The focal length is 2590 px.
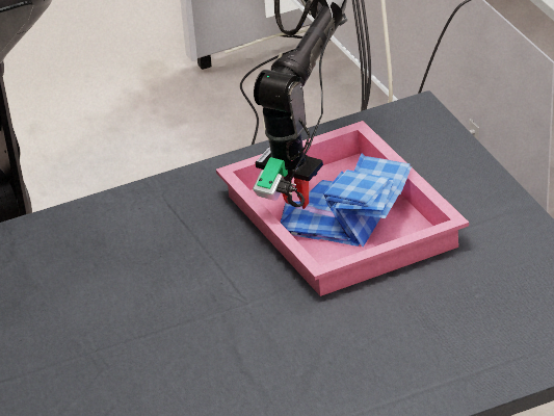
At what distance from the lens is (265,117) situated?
4364 millimetres

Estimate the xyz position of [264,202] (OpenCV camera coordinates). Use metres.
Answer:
(-0.022, -0.010, 4.569)

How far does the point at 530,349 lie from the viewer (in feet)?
13.68

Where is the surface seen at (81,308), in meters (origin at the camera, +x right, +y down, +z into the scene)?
(-0.328, 0.168, 4.352)

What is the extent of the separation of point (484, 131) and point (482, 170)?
0.81 meters

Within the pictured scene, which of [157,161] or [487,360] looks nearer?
[487,360]

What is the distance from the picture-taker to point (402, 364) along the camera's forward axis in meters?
4.16

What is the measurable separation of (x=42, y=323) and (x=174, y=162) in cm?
212.2

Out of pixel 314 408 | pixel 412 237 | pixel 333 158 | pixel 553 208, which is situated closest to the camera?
pixel 314 408

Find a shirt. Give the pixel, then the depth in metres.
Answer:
(340, 205), 4.405 metres

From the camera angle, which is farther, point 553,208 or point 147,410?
point 553,208

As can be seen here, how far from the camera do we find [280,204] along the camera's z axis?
456.0 centimetres

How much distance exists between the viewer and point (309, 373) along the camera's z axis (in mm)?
4160

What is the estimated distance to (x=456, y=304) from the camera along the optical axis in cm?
428.7

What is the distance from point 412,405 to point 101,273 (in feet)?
2.15

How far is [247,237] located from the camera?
176.77 inches

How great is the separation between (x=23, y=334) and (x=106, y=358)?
16.3 centimetres

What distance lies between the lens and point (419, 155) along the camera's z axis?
466.6cm
